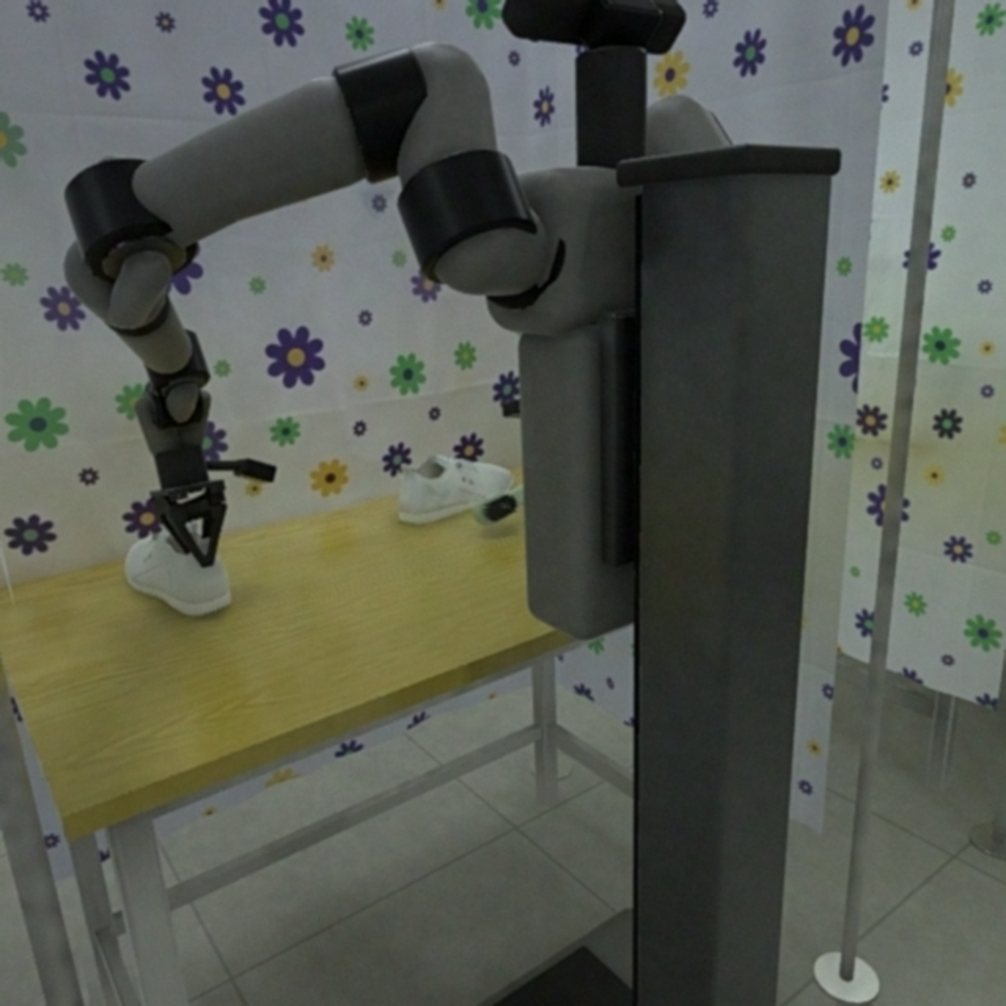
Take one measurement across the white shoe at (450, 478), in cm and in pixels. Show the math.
True size ~ 9.6 cm
Opposite edges: (445, 456), (460, 512)
Apparent size = sqrt((460 - 445)**2 + (512 - 456)**2) = 58 px
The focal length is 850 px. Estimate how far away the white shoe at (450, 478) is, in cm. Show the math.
Distance from the camera = focal length * true size / apparent size = 850 * 9.6 / 58 = 140.7 cm
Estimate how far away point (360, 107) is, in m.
0.625
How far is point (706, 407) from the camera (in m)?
0.636
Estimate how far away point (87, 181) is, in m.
0.644
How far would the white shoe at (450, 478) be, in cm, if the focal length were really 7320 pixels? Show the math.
Distance from the camera = focal length * true size / apparent size = 7320 * 9.6 / 58 = 1211.6 cm
